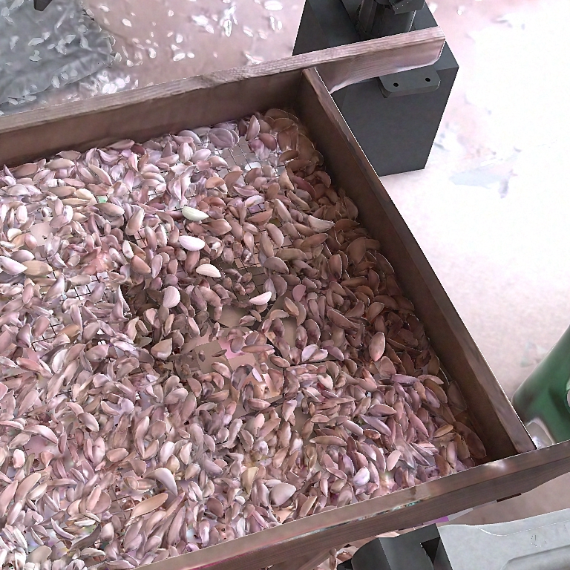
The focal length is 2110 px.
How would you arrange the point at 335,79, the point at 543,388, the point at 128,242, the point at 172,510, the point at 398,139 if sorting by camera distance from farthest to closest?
1. the point at 398,139
2. the point at 543,388
3. the point at 335,79
4. the point at 128,242
5. the point at 172,510

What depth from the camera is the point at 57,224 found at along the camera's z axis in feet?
6.60

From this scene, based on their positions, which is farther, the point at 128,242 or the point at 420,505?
the point at 128,242

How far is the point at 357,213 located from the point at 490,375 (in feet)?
0.78

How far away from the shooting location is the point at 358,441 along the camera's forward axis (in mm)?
1943

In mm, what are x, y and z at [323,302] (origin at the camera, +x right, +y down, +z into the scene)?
(37, 17, 2029)

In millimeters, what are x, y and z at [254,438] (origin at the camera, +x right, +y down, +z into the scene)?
(-28, 140, 1928)

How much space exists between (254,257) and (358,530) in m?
0.32

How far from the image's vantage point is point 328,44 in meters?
2.44

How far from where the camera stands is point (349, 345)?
201.4cm

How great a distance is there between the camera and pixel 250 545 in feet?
5.91

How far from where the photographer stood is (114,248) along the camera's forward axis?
6.635ft

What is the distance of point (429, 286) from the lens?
2004 millimetres

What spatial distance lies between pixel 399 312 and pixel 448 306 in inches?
2.62

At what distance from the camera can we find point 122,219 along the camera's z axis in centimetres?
204.7

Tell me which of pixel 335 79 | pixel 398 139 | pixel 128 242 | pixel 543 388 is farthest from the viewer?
pixel 398 139

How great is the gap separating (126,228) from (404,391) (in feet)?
1.01

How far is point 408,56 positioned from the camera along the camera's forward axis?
2181mm

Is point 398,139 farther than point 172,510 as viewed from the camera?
Yes

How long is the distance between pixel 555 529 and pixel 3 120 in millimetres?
719

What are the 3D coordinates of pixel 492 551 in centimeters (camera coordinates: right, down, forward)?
(15.5, 19.9, 157.9)

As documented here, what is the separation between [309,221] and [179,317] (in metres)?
0.18
